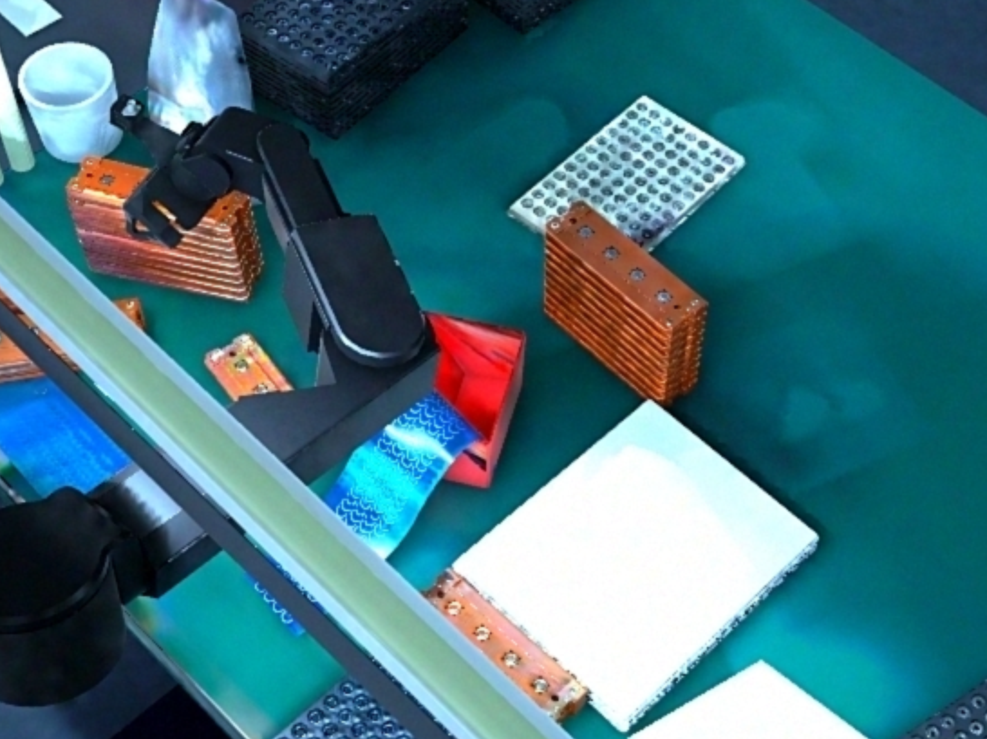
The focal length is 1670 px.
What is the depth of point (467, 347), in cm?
183.3
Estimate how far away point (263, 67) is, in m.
2.071
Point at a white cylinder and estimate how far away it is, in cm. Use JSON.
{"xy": [51, 96], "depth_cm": 205.3}
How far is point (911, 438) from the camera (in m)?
1.844
